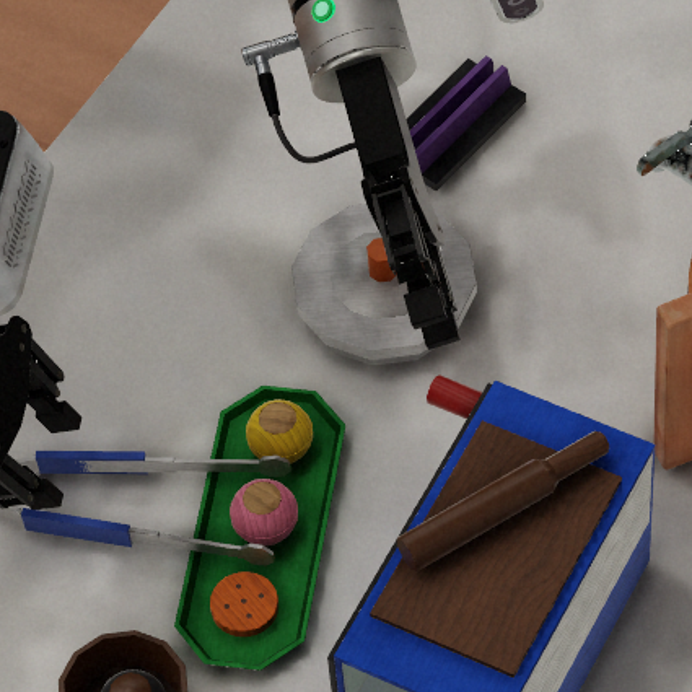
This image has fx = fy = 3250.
Query: How far away from the viewer does the holder at (464, 90) sit? Use a full sentence.
Result: The holder at (464, 90) is at a depth of 1.89 meters.
Query: What's the camera's distance to the point at (127, 507)? Use a full sentence.
Result: The depth of the point at (127, 507) is 1.77 meters.
Query: Guess how far the point at (197, 315) is from the lens. Use a full sentence.
Result: The distance from the camera to the point at (197, 315) is 1.84 meters.
Query: how about the point at (469, 670), is it farther than 3 meters from the camera
Result: No.
